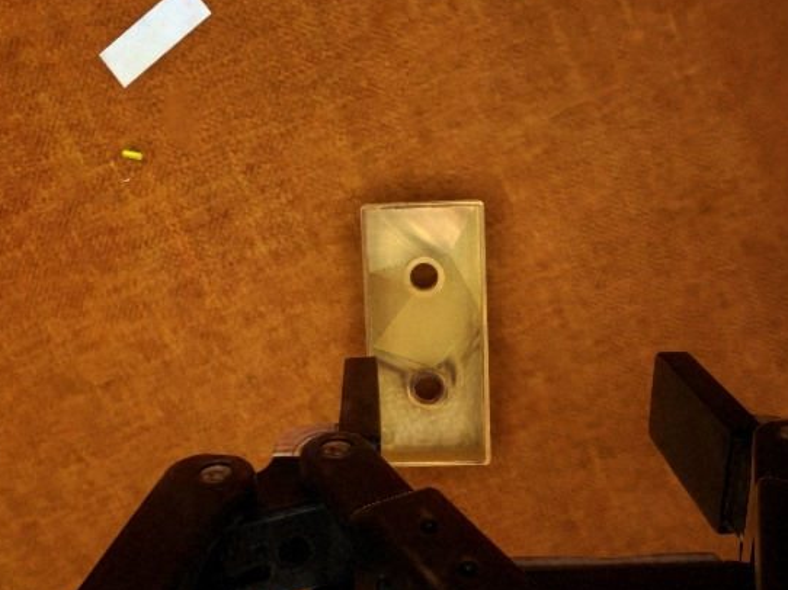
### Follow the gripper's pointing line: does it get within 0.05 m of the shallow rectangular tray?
Yes.

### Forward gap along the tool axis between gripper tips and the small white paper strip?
About 0.09 m.

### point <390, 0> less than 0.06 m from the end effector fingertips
No.

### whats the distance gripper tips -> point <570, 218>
About 0.09 m.

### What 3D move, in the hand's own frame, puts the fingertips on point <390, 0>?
0.02 m left, then 0.09 m up, then 0.10 m forward.

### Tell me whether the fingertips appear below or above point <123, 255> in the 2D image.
Below.

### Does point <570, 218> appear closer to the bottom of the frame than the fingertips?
No.

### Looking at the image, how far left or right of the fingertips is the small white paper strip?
0.10 m left.

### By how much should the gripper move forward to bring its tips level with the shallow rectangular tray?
About 0.08 m.

